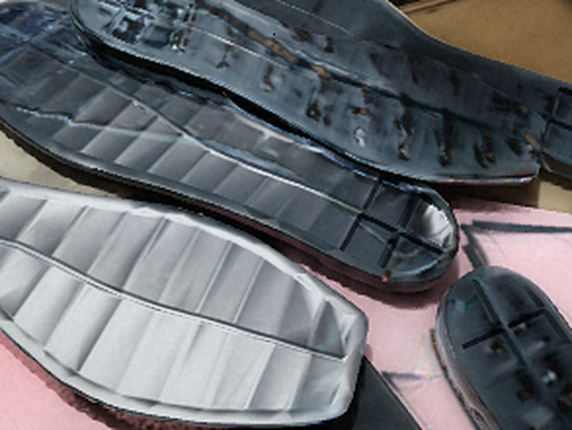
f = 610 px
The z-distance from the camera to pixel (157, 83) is 11 inches.
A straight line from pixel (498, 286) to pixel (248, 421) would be 4 inches long.
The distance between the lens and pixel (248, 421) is 8 inches.
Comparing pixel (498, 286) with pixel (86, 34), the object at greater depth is pixel (86, 34).
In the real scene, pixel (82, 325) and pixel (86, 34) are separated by 5 inches, point to point.
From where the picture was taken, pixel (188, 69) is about 11 inches away.
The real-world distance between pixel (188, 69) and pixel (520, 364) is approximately 7 inches.
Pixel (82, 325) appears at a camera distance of 9 inches.
